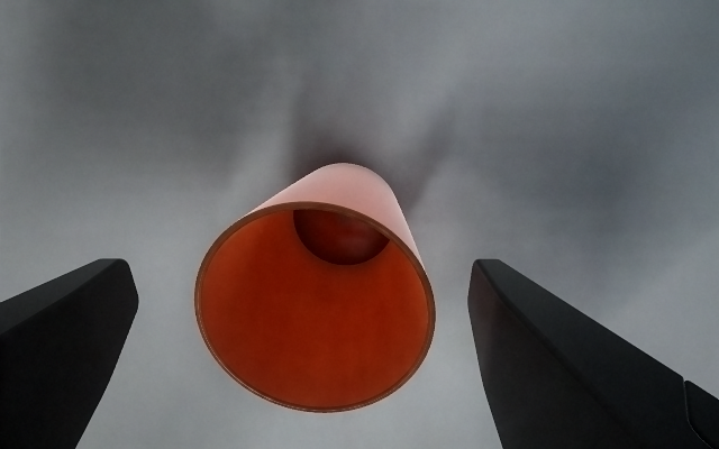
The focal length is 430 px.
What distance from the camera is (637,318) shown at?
0.128 metres

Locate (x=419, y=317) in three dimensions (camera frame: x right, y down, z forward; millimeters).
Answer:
(11, 17, 79)

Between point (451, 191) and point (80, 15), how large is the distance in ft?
0.346

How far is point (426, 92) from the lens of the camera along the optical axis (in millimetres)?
110

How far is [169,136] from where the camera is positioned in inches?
4.69

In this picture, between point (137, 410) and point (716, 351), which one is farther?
point (137, 410)

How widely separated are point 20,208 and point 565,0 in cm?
15.9

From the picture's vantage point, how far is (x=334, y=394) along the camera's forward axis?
8.3 cm

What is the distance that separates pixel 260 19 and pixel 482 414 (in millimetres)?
136

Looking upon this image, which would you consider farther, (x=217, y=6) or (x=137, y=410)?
(x=137, y=410)

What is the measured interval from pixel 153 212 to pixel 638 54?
0.134 metres

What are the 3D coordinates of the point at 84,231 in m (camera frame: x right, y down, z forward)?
(-0.083, 0.002, 0.131)

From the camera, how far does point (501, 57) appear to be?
0.349ft

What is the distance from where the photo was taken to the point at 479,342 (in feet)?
0.234

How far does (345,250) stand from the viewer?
124mm

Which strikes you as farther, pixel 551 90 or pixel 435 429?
pixel 435 429

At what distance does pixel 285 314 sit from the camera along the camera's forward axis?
3.91 inches
